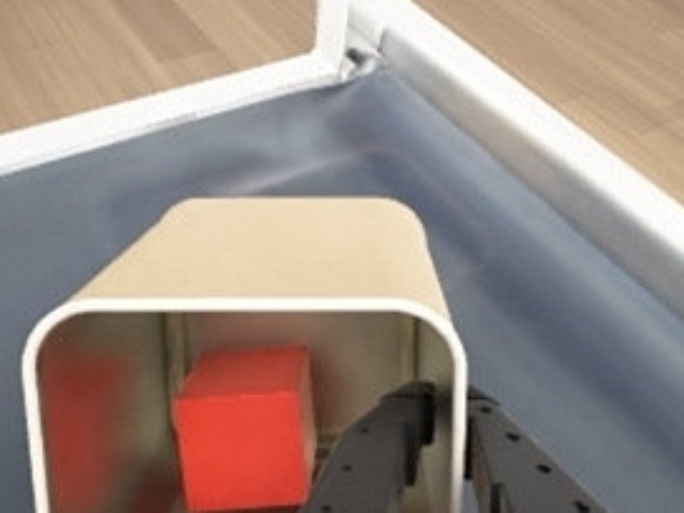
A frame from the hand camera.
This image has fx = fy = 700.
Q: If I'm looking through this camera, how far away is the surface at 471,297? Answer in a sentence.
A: The distance from the camera to the surface at 471,297 is 284 mm.
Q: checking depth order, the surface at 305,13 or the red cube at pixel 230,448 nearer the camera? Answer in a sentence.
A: Out of the surface at 305,13 and the red cube at pixel 230,448, closest to the camera is the red cube at pixel 230,448.
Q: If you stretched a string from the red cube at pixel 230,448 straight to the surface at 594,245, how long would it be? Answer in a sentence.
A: Going straight from the red cube at pixel 230,448 to the surface at 594,245 covers 190 mm.
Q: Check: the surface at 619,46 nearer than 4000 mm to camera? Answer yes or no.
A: yes
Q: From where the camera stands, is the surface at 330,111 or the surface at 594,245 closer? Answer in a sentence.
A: Of the two, the surface at 330,111 and the surface at 594,245, the one nearest the camera is the surface at 594,245.
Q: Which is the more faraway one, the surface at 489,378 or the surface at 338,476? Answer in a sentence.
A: As for the surface at 489,378 and the surface at 338,476, the farther away is the surface at 489,378.
